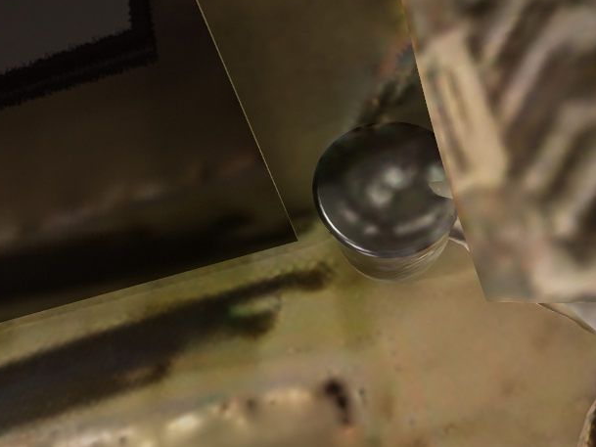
Query: Quick check: how far is the dark grey cylinder seen at 381,203 from the spot at 160,193? [m]
Result: About 0.062m
Query: Find the depth of the dark grey cylinder seen at 381,203. [m]
Result: About 0.172m
Query: distance from camera to the spot at 145,128? [m]
Result: About 0.128m
Query: Can you see whether the spot at 32,147 or the spot at 121,184 is farther from the camera?
Result: The spot at 121,184
Query: Estimate the camera's range to the spot at 538,177. [m]
Result: About 0.117m
Query: Tell me if the spot at 437,171 is beyond 0.069m from the camera.
Result: Yes
